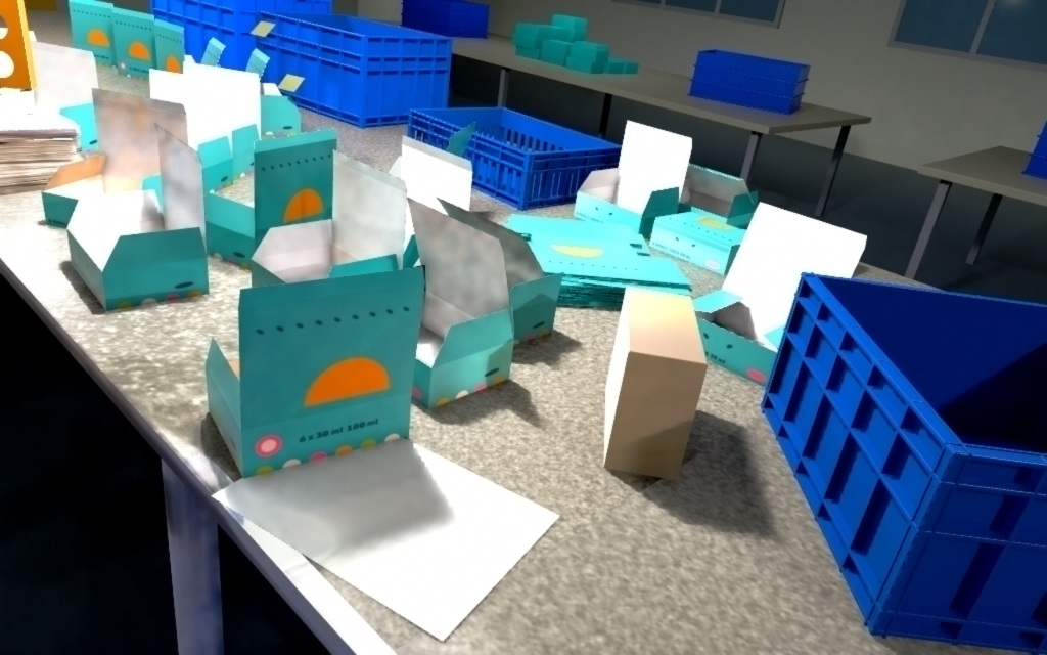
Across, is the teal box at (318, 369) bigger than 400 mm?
No
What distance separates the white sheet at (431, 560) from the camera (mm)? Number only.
721
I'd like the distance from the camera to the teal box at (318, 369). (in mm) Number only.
779
